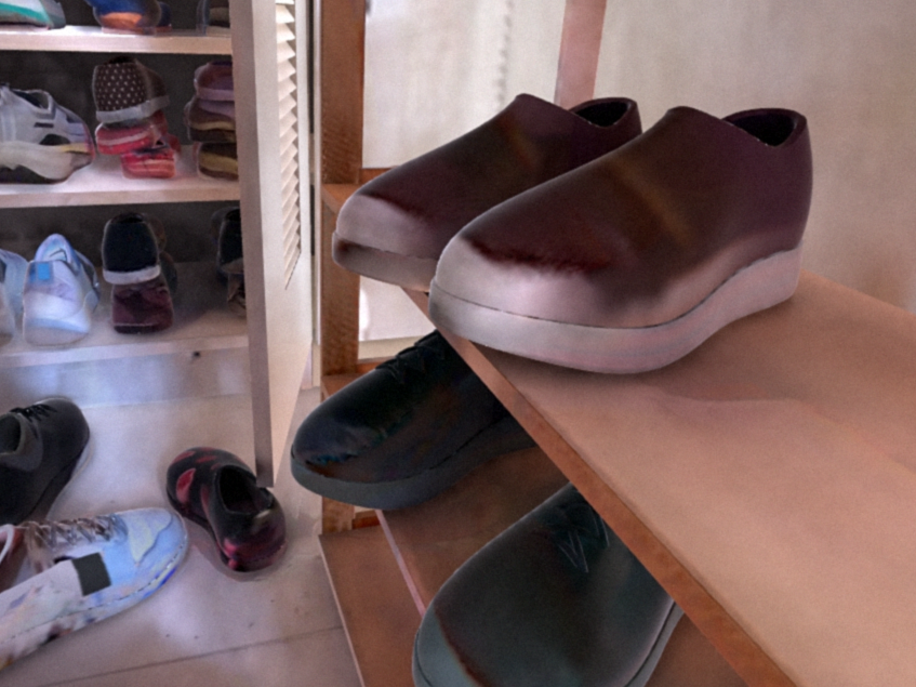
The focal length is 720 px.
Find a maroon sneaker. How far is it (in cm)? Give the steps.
Position in the image: (733, 240)
Endpoints: (588, 163), (691, 350)
Span in pixels = sqrt((691 - 588)^2 + (350 - 163)^2) = 213 px
Actual span ≈ 9.2 cm
Depth = focal length * actual span / span in pixels = 720 * 9.2 / 213 = 31.1 cm
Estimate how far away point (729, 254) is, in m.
0.327
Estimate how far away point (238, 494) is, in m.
0.857
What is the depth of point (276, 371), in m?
0.733
